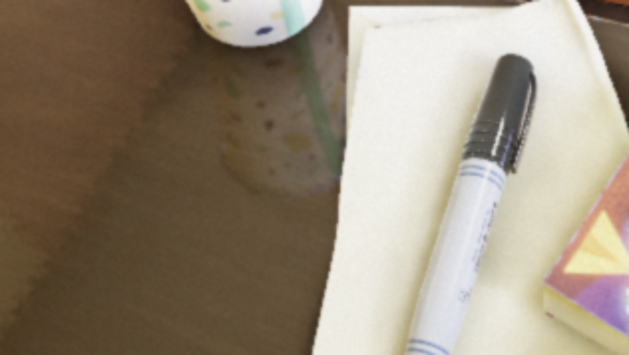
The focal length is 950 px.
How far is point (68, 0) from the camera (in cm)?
46.0
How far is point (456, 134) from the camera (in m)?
0.386
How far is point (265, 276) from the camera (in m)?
0.365
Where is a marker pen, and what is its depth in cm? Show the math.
Location: (452, 276)
Edge pixels: (428, 265), (475, 279)
Size in the image = sqrt((475 - 428)**2 + (279 - 265)**2) = 49 px
True size ~ 1.7 cm
Distance from the camera = focal length * true size / size in the image = 950 * 1.7 / 49 = 33.0 cm
